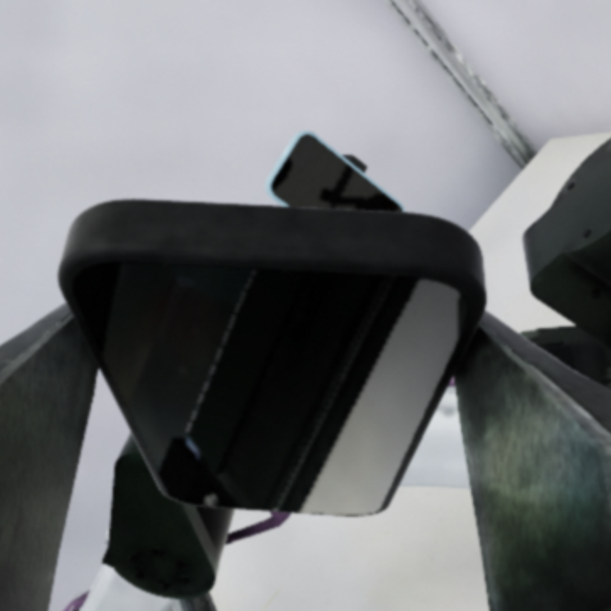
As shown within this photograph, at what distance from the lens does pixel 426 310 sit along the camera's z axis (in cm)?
12.3

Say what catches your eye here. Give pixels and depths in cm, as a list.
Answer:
- black phone (263, 414): 16.7 cm

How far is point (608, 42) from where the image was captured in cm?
74.0

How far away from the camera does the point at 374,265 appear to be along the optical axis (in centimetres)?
11.3

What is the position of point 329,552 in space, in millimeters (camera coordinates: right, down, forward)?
(22, 237, 665)

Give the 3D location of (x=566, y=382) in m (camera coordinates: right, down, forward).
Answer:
(0.039, 0.012, 0.107)

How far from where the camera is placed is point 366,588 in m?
0.597

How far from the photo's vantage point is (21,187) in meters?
0.816

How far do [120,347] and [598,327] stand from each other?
20.9cm

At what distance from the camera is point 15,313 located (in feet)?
2.732

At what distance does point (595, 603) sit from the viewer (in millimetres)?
85

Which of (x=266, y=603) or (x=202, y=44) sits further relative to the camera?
(x=202, y=44)

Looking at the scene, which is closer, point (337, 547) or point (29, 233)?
point (337, 547)

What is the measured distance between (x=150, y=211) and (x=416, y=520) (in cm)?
55.0

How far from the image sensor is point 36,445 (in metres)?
0.113

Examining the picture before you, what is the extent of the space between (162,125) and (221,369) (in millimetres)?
765

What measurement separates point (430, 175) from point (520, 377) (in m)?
0.902
